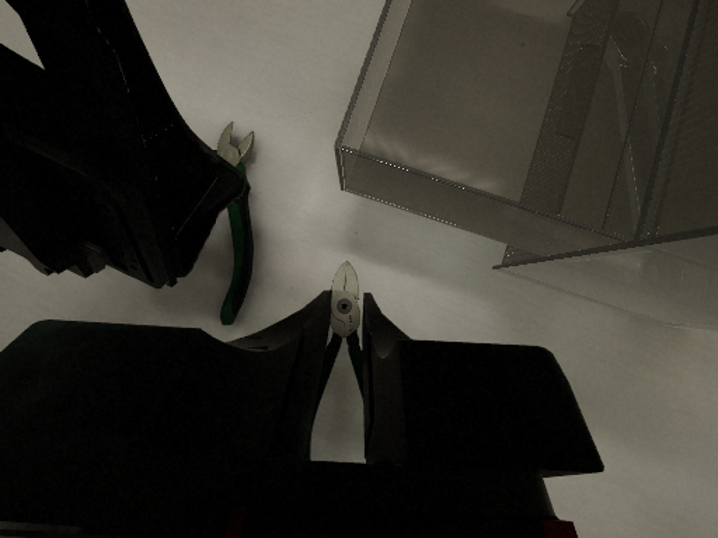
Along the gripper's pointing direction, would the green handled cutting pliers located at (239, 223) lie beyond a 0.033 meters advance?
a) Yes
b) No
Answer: a) Yes
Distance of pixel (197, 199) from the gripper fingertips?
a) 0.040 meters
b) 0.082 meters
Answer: b) 0.082 meters
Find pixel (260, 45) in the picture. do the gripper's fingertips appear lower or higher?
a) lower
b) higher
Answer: a) lower
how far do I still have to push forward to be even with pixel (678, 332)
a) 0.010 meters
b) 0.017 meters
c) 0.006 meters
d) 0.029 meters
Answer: d) 0.029 meters
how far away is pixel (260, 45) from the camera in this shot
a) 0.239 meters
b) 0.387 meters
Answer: a) 0.239 meters
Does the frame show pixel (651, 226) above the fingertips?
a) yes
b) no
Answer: a) yes
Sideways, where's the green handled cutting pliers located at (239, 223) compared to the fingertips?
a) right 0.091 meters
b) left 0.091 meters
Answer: b) left 0.091 meters
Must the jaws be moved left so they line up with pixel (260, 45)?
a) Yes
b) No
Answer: a) Yes
